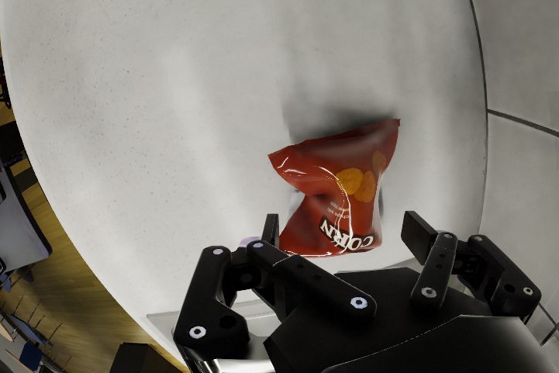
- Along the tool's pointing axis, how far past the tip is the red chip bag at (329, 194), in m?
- 0.054 m
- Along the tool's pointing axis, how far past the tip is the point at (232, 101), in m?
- 0.080 m
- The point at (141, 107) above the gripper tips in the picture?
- Yes
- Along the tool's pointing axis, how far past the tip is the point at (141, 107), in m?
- 0.074 m
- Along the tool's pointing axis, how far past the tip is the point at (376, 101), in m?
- 0.088 m
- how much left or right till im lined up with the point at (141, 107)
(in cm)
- 19.0 cm to the left
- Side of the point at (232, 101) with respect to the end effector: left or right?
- Left
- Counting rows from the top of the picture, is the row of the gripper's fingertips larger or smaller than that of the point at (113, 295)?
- Smaller
